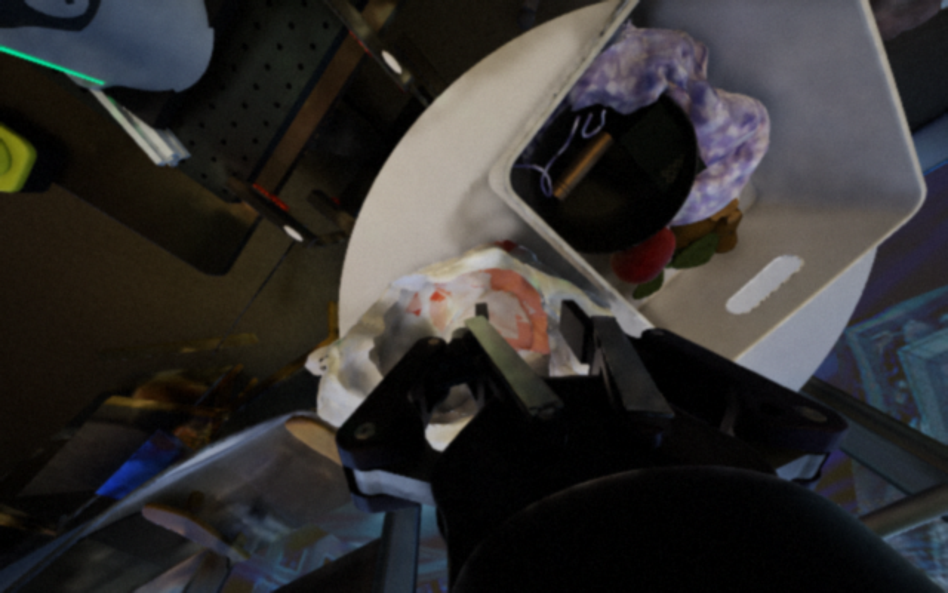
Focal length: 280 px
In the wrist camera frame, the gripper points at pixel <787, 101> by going up.
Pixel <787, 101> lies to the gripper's right.
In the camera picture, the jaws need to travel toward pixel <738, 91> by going up.
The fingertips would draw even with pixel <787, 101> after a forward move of 21 cm.
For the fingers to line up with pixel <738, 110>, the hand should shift 25 cm right.
